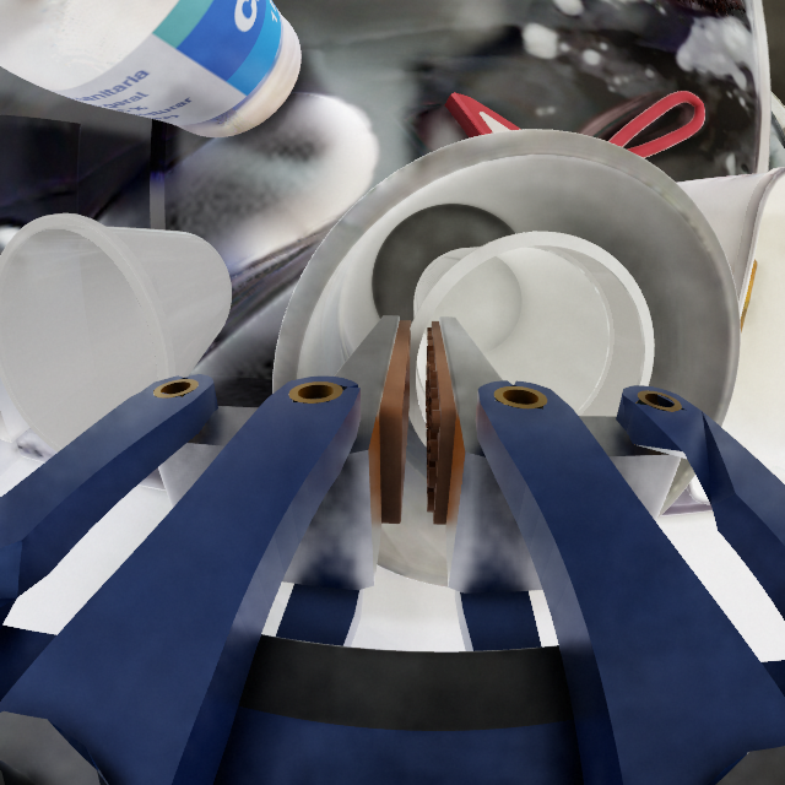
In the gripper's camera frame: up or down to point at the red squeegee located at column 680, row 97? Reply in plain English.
Looks like up.

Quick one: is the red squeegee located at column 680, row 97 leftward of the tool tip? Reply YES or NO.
NO

